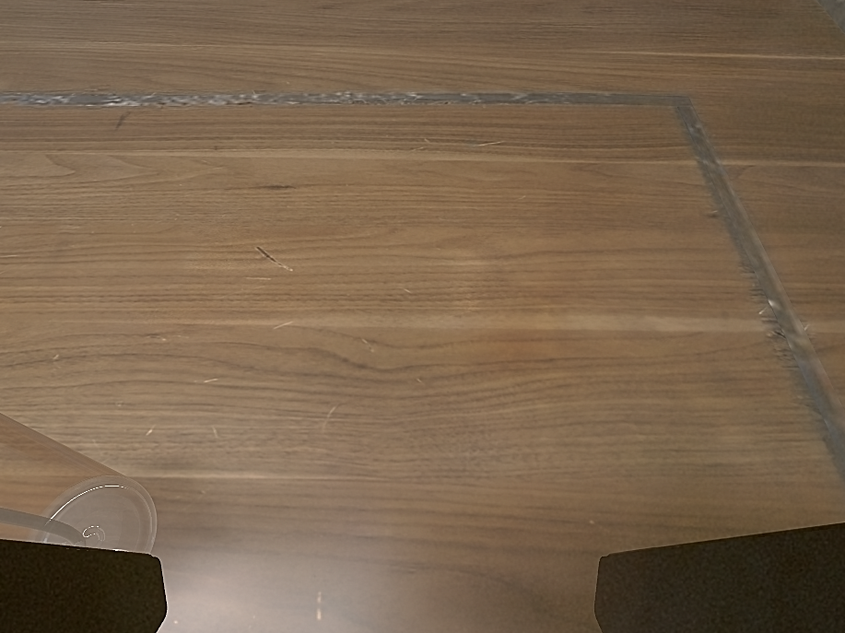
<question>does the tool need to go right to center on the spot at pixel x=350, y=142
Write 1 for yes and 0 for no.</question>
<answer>0</answer>
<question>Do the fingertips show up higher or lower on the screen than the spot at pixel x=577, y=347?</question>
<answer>lower</answer>
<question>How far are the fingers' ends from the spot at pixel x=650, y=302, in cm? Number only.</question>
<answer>33.5</answer>
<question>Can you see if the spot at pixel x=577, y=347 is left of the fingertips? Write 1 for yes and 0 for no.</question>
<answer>0</answer>
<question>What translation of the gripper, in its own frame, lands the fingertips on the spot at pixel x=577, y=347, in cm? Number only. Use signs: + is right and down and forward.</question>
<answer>[12.0, 3.6, 25.4]</answer>
